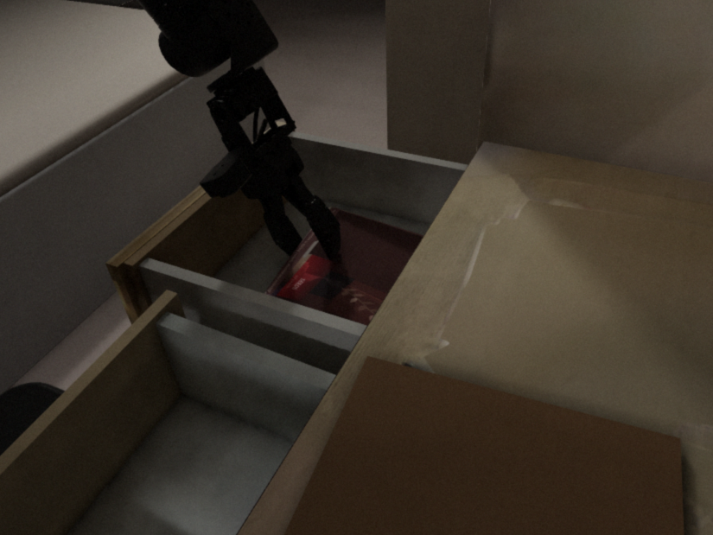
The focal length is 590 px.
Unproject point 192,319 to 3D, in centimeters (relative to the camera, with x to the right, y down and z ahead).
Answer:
(-21.6, 6.8, 77.5)

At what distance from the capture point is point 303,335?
0.688 metres

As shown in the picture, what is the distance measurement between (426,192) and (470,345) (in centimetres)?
40.3

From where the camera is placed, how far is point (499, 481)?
0.465m

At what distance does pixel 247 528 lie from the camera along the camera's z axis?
1.504ft

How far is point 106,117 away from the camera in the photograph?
1544 millimetres

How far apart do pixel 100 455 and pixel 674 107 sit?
31.37 inches

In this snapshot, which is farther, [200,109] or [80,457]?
[200,109]

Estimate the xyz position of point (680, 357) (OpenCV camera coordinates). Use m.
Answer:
(0.308, 0.085, 0.563)

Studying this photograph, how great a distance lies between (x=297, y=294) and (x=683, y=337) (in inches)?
18.39

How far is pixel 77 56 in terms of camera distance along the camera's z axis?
1842mm

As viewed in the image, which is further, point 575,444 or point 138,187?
point 138,187

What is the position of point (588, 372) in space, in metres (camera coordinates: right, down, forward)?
(0.218, 0.099, 0.554)

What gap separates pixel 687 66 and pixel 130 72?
1.515 metres

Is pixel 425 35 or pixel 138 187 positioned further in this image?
pixel 138 187

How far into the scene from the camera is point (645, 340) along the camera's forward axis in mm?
581

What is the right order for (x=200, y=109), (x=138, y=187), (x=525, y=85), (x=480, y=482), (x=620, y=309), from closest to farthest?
(x=480, y=482)
(x=620, y=309)
(x=525, y=85)
(x=138, y=187)
(x=200, y=109)

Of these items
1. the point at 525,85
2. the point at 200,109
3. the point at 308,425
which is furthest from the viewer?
the point at 200,109

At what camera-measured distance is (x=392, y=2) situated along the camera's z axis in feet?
3.472

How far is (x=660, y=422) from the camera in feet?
1.678

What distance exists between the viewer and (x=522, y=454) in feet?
1.579

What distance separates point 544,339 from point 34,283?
4.333 ft

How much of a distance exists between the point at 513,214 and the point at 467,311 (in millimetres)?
186
